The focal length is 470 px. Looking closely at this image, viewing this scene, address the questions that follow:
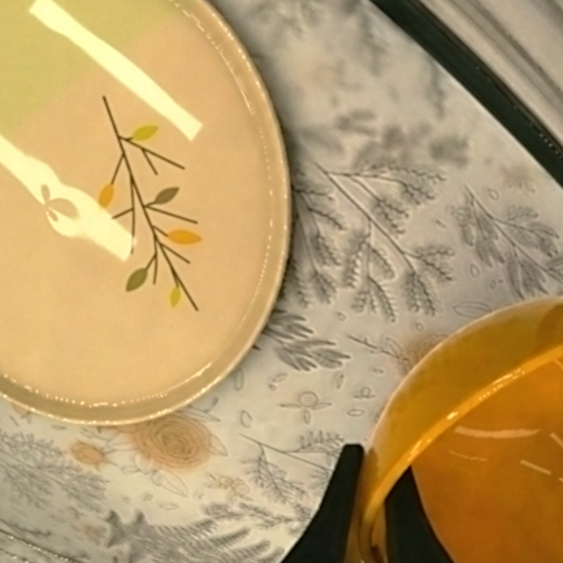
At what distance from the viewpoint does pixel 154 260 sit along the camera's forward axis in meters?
0.191

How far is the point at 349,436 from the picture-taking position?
23.9 cm

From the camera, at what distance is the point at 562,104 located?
0.184 m

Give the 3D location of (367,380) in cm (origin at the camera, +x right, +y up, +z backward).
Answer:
(4.0, -4.9, -22.4)

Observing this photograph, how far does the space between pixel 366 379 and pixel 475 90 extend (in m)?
0.145

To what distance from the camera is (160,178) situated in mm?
177

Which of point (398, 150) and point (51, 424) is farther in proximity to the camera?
point (51, 424)

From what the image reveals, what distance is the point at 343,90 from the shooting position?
0.558 ft

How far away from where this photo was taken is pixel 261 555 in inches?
11.20

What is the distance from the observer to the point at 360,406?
0.231 meters

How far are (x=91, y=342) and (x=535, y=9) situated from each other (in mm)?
251

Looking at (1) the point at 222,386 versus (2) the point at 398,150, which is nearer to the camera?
(2) the point at 398,150

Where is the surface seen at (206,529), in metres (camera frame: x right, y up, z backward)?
(-0.055, -0.158, -0.272)

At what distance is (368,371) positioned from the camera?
222 millimetres

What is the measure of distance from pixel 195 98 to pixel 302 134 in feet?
0.146

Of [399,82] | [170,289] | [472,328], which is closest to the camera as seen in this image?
[472,328]

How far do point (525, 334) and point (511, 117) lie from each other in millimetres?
139
